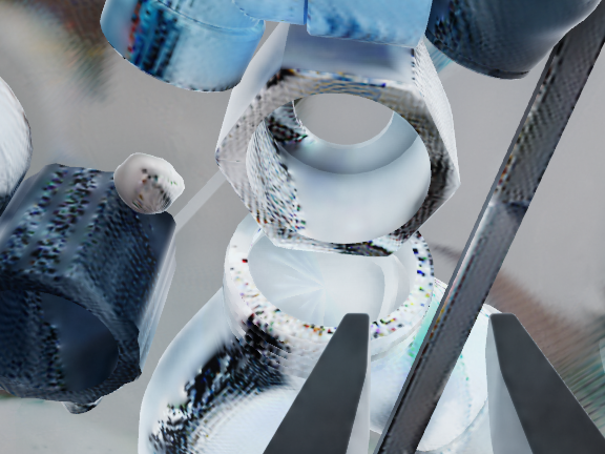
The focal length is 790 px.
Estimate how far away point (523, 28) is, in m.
0.138
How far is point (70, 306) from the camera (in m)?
0.207
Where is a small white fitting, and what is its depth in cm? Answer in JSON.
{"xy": [150, 176], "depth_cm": 18.1}
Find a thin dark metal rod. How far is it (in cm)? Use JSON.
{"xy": [491, 232], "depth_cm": 17.1}
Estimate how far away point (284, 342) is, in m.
0.165
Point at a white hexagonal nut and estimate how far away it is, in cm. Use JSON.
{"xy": [393, 192], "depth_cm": 18.1}
